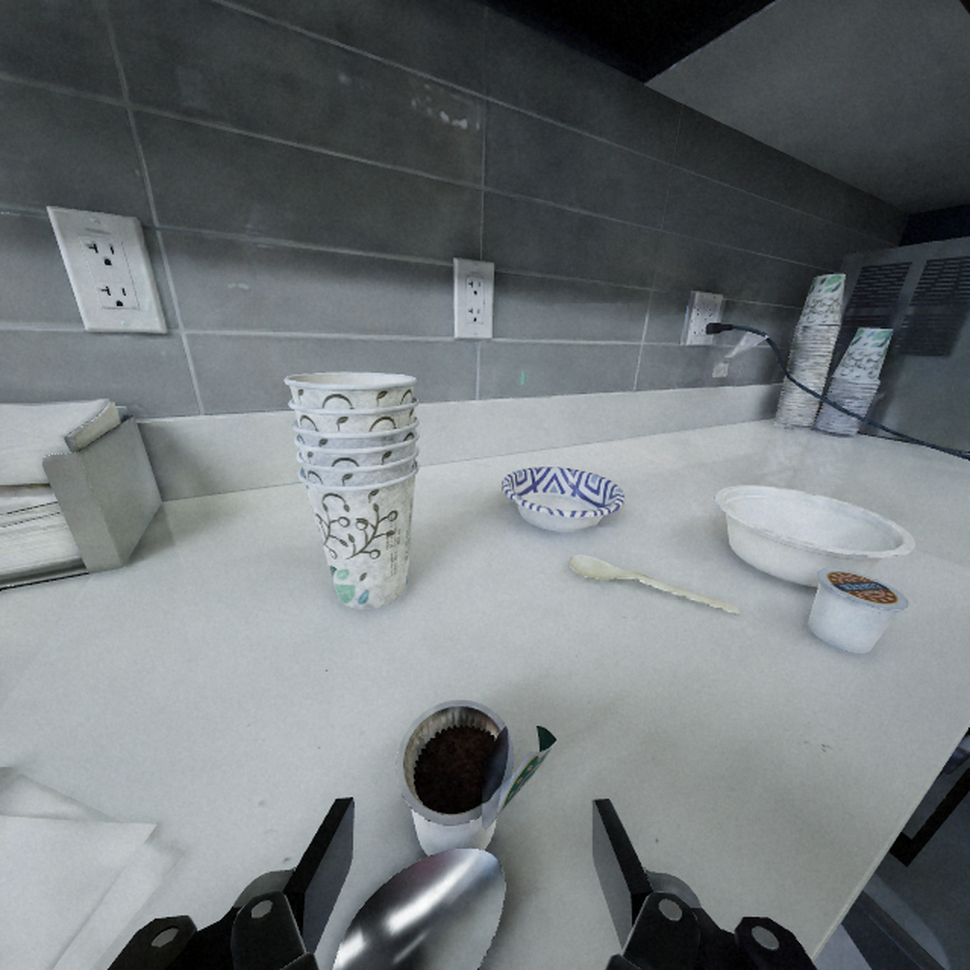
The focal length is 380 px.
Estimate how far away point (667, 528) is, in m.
0.461
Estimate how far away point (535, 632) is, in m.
0.292
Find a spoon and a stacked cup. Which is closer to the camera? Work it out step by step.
Spoon: pixel (587, 569), depth ≈ 37.0 cm
Stacked cup: pixel (328, 391), depth ≈ 23.4 cm
Depths: 23.4 < 37.0
Closer to the camera: stacked cup
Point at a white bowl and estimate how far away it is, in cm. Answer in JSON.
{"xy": [847, 537], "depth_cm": 39.5}
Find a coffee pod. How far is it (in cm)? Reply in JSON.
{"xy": [467, 816], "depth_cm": 14.1}
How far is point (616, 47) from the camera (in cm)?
55.5
